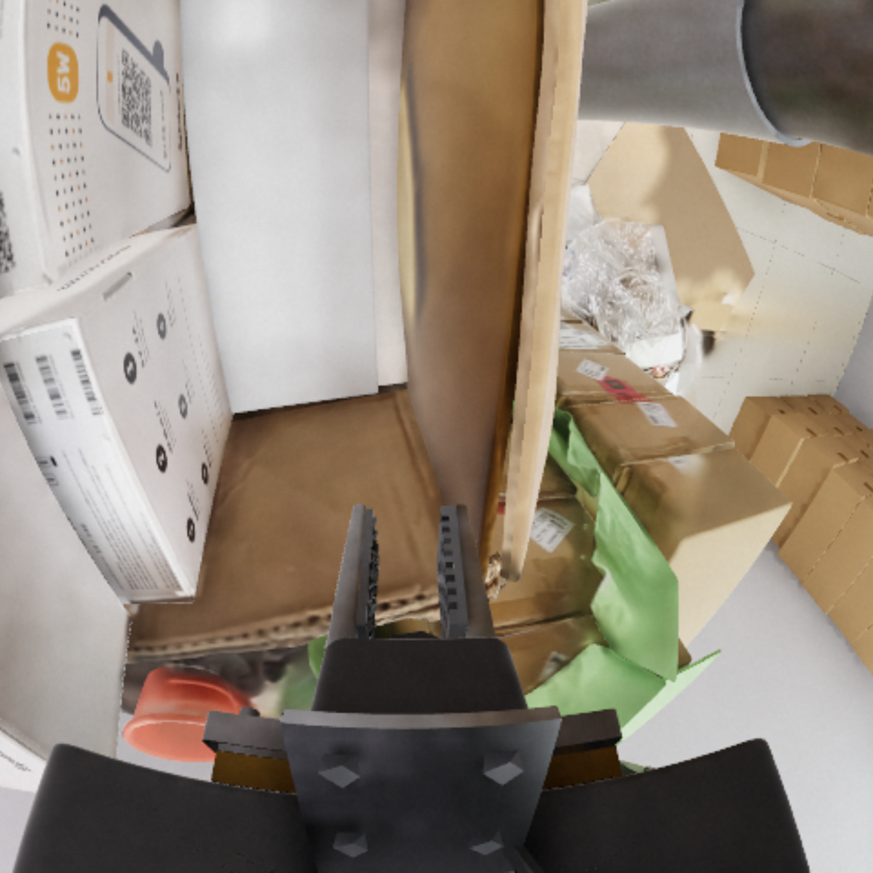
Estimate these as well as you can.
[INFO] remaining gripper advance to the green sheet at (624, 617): 13.8 centimeters
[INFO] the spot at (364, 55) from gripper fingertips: 23.2 centimeters
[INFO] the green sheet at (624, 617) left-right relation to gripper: right
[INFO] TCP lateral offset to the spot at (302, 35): 5.3 centimeters to the left
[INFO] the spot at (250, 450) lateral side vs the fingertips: left
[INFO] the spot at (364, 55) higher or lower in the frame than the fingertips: higher
